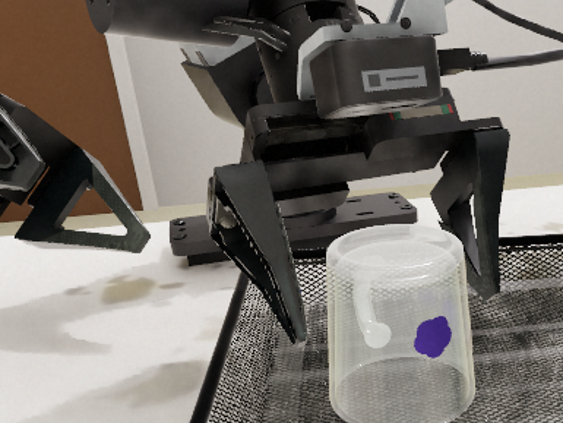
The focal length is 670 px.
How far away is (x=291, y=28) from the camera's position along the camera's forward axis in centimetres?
34.4

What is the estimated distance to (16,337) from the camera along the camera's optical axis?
45.8cm

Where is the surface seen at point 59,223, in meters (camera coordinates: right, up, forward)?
(-0.128, -0.011, 0.453)

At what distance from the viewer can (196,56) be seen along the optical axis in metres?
0.512

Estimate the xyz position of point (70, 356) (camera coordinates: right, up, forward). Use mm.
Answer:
(-117, -87, 422)

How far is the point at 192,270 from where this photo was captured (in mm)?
539

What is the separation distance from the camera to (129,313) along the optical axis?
472 mm

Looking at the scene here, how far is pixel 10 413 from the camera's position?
36.9cm

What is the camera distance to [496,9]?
37.2 cm

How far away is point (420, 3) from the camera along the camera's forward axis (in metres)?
0.266

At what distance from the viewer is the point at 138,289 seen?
0.513 meters
